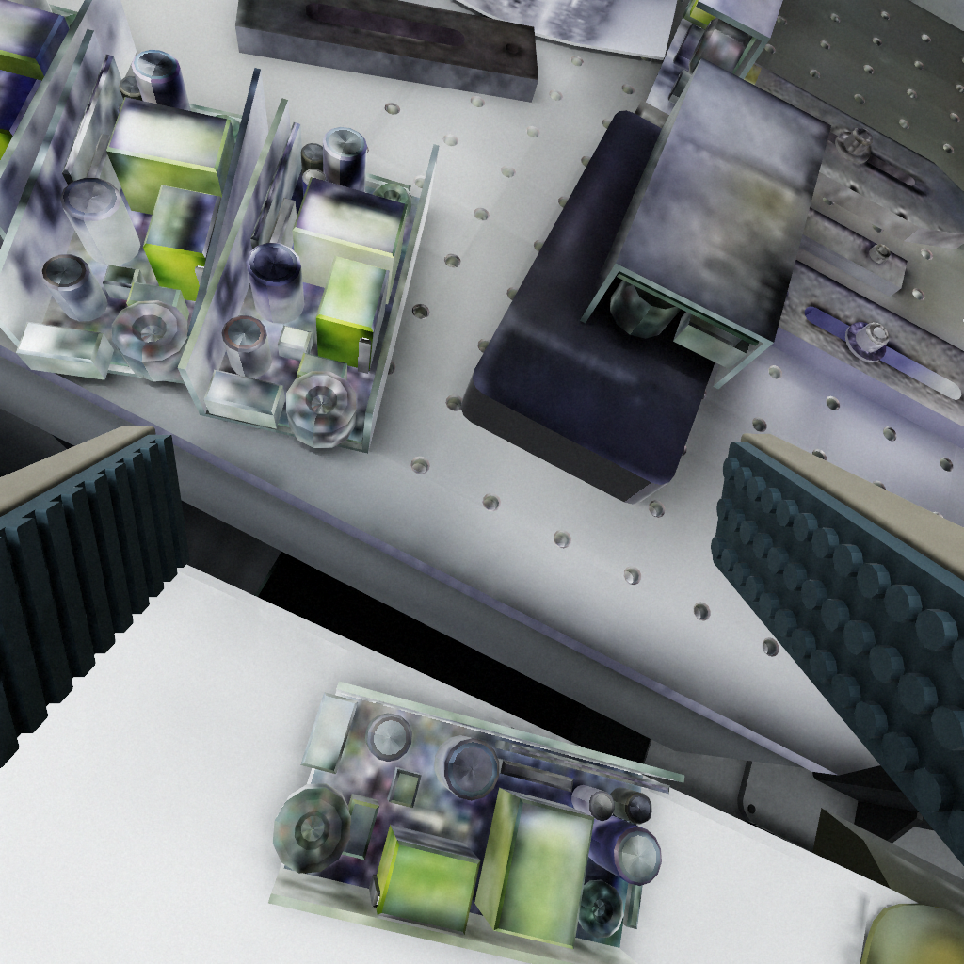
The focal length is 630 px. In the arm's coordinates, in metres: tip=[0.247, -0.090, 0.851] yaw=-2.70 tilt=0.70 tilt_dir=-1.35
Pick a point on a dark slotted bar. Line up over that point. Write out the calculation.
Dark slotted bar: pixel (508, 57)
Where the gripper would land: (351, 679)
Offset right in the picture ≈ 0.034 m
Offset up in the picture ≈ 0.208 m
Picture right, in the arm's axes = (cos(yaw), sin(yaw)) = (cos(-2.70), sin(-2.70)) = (-0.904, -0.427)
Picture up, in the arm's axes = (-sin(yaw), cos(yaw)) = (0.427, -0.904)
Move = offset right * picture right + offset up * picture up = 0.034 * (-0.904, -0.427) + 0.208 * (0.427, -0.904) = (0.058, -0.203) m
Target = tip + move = (0.247, -0.090) + (0.058, -0.203) = (0.305, -0.293) m
Distance to move = sqrt(0.058^2 + (-0.203)^2) = 0.211 m
Already lined up (within 0.02 m)? 0.211 >= 0.02, so no
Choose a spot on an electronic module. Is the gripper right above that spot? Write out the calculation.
Electronic module: pixel (370, 829)
Where the gripper would land: (351, 679)
Offset right in the picture ≈ -0.006 m, after correcting for the viewing angle (in raw pixels, the point is right of the landing spot)
Offset up in the picture ≈ -0.066 m
Picture right, in the arm's axes = (cos(yaw), sin(yaw)) = (cos(-2.70), sin(-2.70)) = (-0.904, -0.427)
Picture up, in the arm's axes = (-sin(yaw), cos(yaw)) = (0.427, -0.904)
Move = offset right * picture right + offset up * picture up = -0.006 * (-0.904, -0.427) + (-0.066) * (0.427, -0.904) = (-0.023, 0.062) m
Target = tip + move = (0.247, -0.090) + (-0.023, 0.062) = (0.224, -0.028) m
Distance to move = sqrt((-0.023)^2 + 0.062^2) = 0.066 m
Lined up (within 0.02 m)? 0.066 >= 0.02, so no
